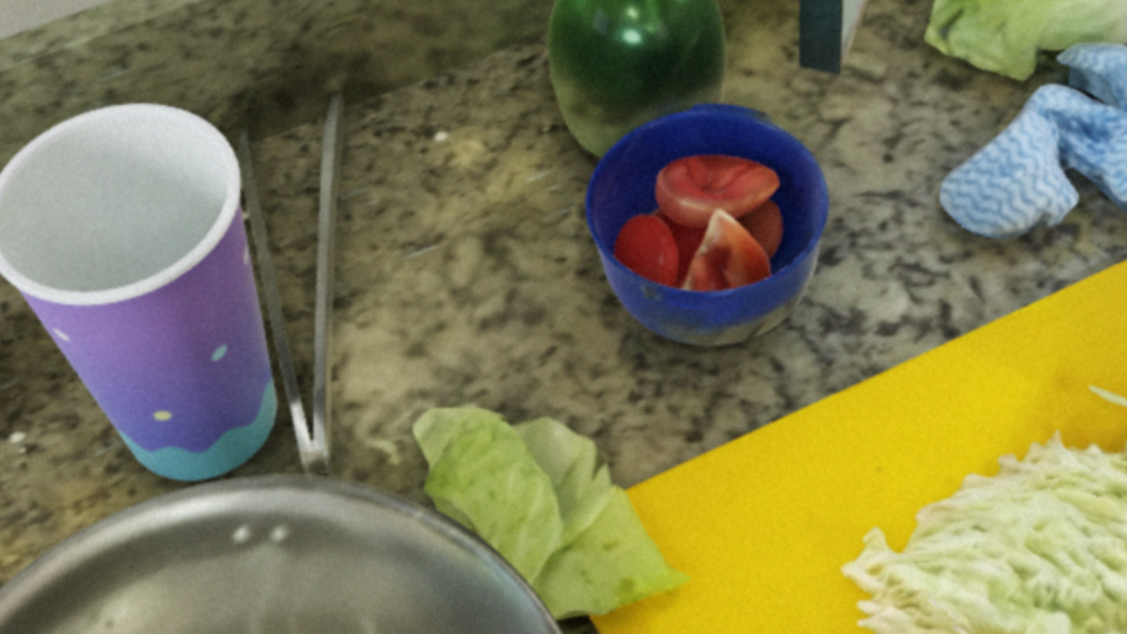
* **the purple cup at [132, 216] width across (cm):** 9.4
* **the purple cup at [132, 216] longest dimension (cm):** 16.8
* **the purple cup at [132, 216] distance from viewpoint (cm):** 102.2
